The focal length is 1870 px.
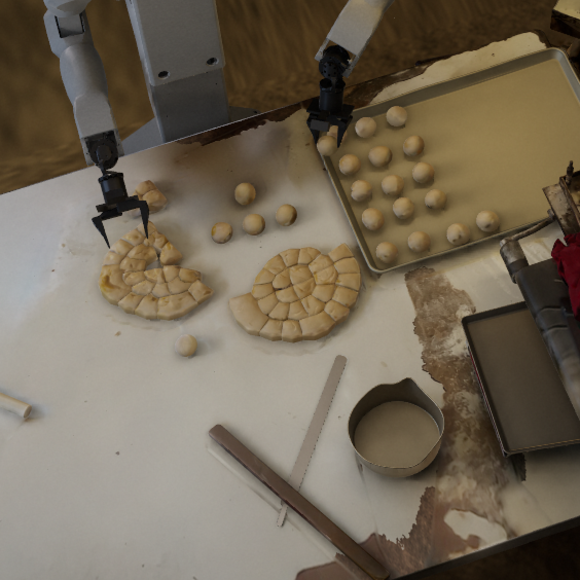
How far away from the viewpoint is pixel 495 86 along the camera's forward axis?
184.17 inches

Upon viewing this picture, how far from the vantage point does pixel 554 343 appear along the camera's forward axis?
13.560 feet

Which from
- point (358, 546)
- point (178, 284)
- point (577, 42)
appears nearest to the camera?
point (358, 546)

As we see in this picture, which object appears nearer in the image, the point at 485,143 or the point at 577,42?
the point at 485,143

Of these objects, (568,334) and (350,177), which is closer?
(568,334)

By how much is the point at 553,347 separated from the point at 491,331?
0.166 metres

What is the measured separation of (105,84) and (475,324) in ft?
3.569

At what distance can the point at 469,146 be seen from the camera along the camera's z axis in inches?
181.18

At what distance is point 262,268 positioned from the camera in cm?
445.2

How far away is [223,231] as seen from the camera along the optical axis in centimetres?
449.6

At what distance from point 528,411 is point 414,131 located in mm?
860

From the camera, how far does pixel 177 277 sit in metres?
4.443

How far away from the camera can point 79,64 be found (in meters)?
4.544

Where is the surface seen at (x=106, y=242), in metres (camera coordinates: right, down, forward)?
(-0.433, -0.113, 4.415)

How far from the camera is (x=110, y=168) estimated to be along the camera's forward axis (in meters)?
4.473

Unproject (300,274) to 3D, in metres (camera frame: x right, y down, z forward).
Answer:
(0.026, -0.038, 4.425)

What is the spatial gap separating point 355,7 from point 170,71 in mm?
466
